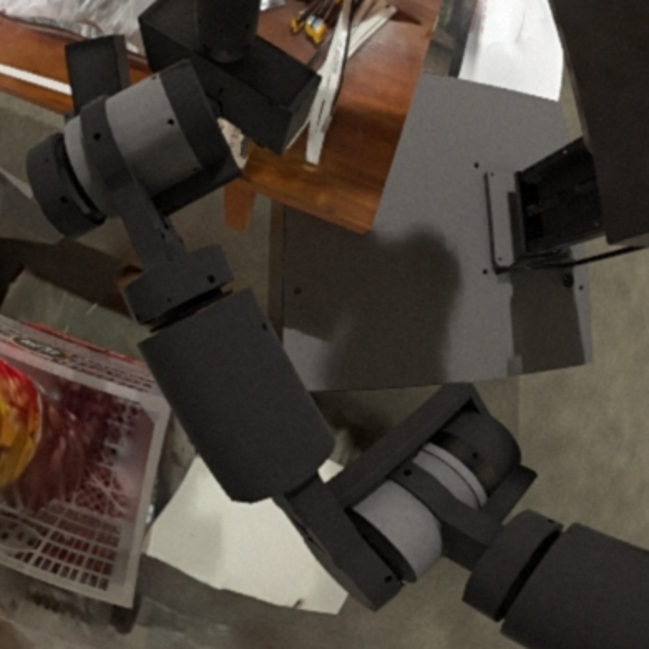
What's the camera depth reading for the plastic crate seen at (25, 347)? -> approximately 51 centimeters
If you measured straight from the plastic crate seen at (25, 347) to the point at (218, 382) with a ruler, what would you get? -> approximately 48 centimeters
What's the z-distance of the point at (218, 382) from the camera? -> approximately 19 centimeters
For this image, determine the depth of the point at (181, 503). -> approximately 63 centimeters
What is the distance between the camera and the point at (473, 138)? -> approximately 70 centimeters
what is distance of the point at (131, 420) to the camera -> approximately 73 centimeters
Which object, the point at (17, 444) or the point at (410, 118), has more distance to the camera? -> the point at (410, 118)
